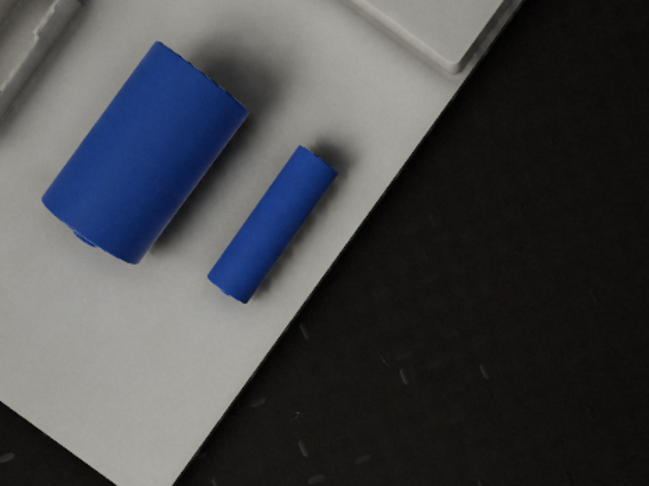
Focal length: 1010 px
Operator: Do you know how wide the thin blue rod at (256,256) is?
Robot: 1.5 centimeters
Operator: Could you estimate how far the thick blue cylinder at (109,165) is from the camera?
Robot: Roughly 28.5 centimeters.
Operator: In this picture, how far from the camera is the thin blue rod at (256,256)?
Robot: That's 30.4 centimeters.
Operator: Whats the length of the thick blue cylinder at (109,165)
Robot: Around 5.8 centimeters long.
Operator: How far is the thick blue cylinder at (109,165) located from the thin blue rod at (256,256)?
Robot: 4.9 centimeters
